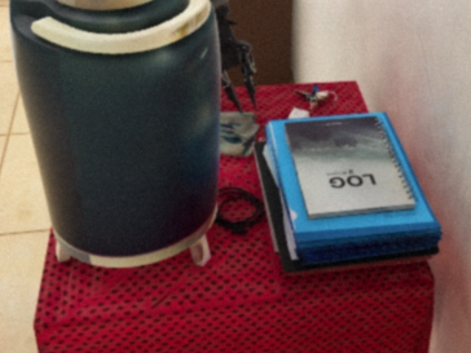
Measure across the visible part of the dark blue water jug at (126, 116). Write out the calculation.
Actual size ≈ 24.6 cm
Opposite edges: (27, 118), (219, 116)
Size in pixels = √((219 − 27)² + (118 − 116)²) = 192 px
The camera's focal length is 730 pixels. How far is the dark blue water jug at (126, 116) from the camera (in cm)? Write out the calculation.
Depth = focal length × actual size ÷ size in pixels = 730 × 24.6 ÷ 192 = 93.5 cm
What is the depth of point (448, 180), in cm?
122.7
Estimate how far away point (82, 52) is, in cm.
84.9
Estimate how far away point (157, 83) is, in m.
0.88
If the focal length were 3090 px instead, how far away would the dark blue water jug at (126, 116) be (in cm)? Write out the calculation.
Depth = focal length × actual size ÷ size in pixels = 3090 × 24.6 ÷ 192 = 395.9 cm
